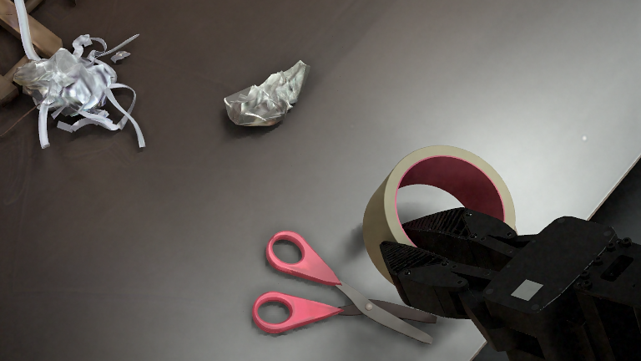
[request] Work out whether point [509, 327] or the pink handled scissors at [305, 269] is the more distant one.
[reply] the pink handled scissors at [305, 269]
[request] Judge whether the tape roll at [429, 165] lies more than 0.65 meters away from the camera. Yes or no?
[reply] yes
[request] What's the length of the vector from the tape roll at [429, 165] to the pink handled scissors at [305, 269] (m)?
[reply] 0.119 meters
[request] Tell me the distance from the camera to point [269, 277]. [m]
[reply] 0.979 meters
[request] If I'm looking through this camera, how far away is point [47, 54] (m)?
[reply] 1.006 meters
